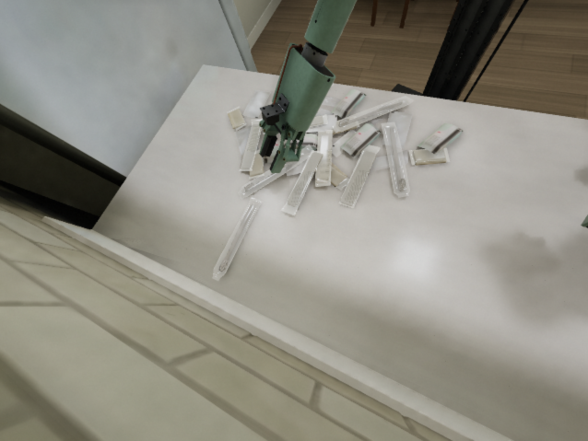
The clear wrapped white toothbrush @ 260,182 is how far from the camera? (Unit: millimetres) Answer: 527 millimeters.
The wrapped cream comb @ 323,171 is how far from the camera? (Unit: millimetres) Answer: 503 millimeters.
The spot at 421,82 is how far from the camera? (Unit: millimetres) Answer: 1676 millimeters.
The spot at 50,27 is how far from the camera? (Unit: millimetres) Answer: 445 millimeters.
